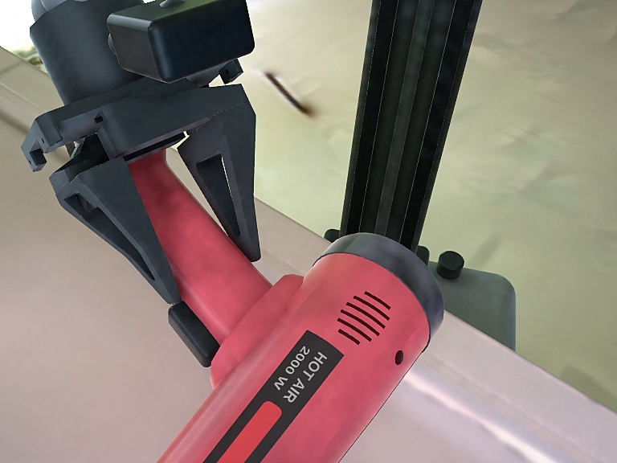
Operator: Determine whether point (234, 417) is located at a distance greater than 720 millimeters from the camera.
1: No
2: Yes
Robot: 1
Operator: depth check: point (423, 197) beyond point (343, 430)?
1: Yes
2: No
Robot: 1
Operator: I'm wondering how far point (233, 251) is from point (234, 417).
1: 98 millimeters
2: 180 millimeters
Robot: 1
